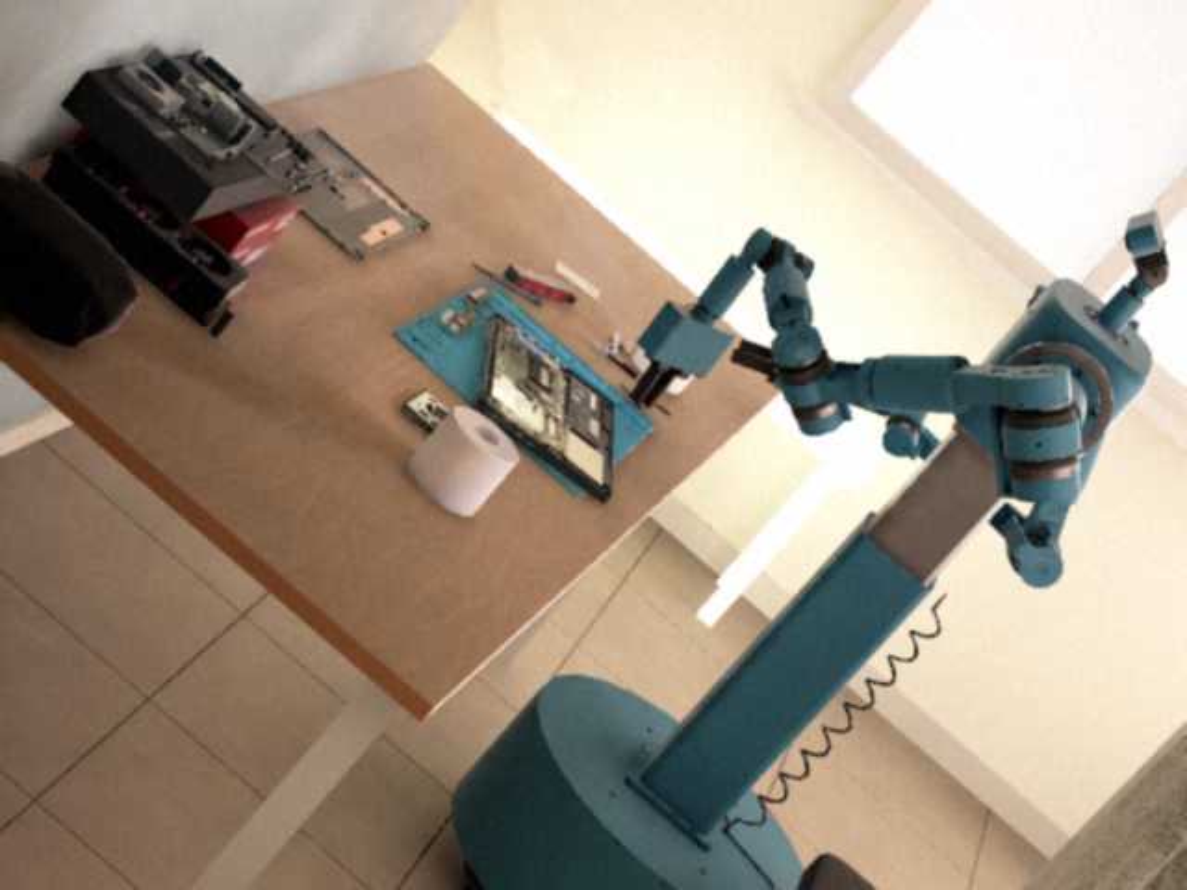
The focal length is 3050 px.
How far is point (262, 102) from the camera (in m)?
4.663
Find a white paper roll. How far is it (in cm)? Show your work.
Location: (444, 458)
Edges: (430, 433), (494, 487)
Size in pixels = sqrt((494 - 430)**2 + (487 - 433)**2) = 84 px
Physical size ~ 10.7 cm
Depth = focal length * physical size / size in pixels = 3050 * 10.7 / 84 = 388.5 cm
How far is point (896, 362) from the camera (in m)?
4.315
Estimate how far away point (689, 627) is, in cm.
635.8
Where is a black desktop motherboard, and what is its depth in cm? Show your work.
Location: (216, 89)
Edges: (157, 45), (313, 181)
Size in pixels = sqrt((313 - 157)**2 + (181 - 45)**2) = 207 px
Physical size ~ 27.4 cm
Depth = focal length * physical size / size in pixels = 3050 * 27.4 / 207 = 403.7 cm
